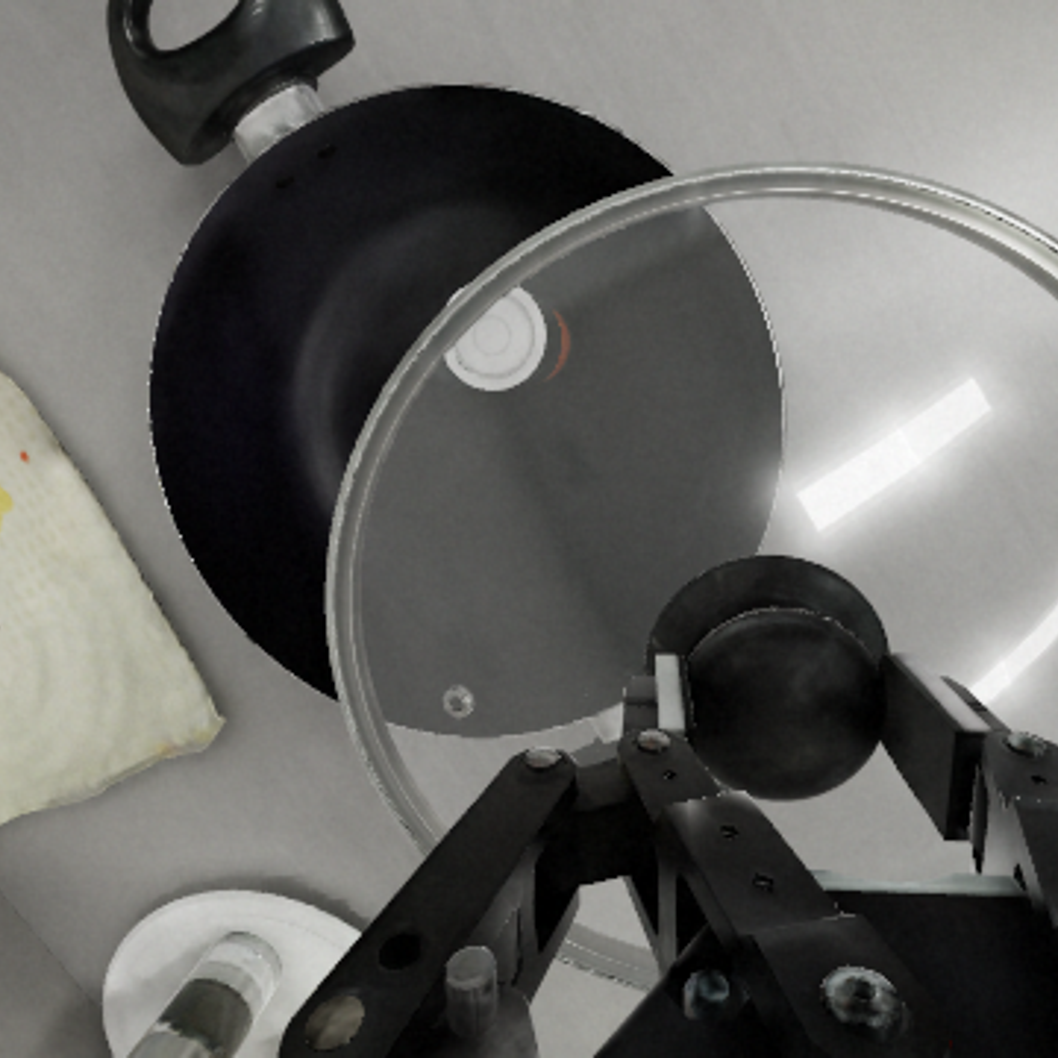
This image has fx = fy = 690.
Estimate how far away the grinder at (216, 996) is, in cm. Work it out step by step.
Physical size: about 4.9 cm
Edges: (188, 975), (254, 1025)
Size in the image = sqrt((254 - 188)^2 + (1025 - 975)^2) = 83 px
Distance from the camera = focal length * physical size / size in the image = 690 * 4.9 / 83 = 40.7 cm
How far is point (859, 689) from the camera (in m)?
0.145
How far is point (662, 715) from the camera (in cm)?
12.8
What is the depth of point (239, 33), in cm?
23.3
